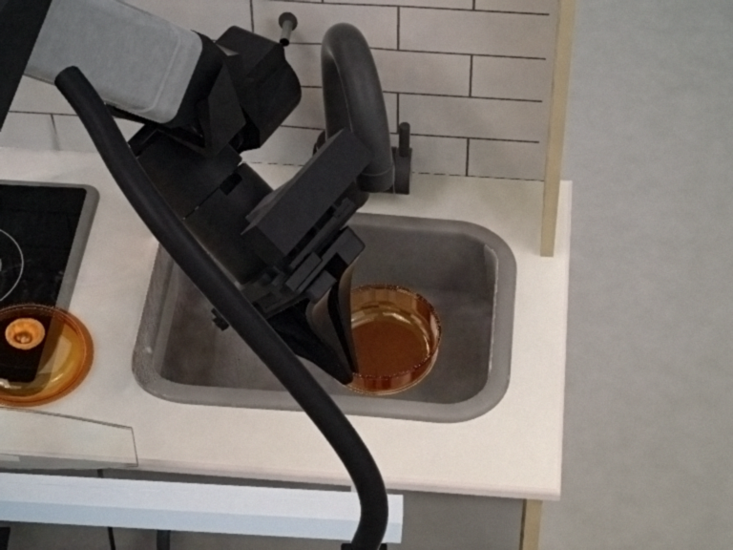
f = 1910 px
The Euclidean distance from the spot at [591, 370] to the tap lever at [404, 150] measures 2.9 feet.
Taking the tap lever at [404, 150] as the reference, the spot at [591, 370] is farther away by 2.7 feet.
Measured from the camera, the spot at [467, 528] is 4.0 feet away.
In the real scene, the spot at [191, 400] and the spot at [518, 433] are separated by 0.7 feet, point to point.
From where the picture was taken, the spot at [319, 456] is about 3.9 feet away.
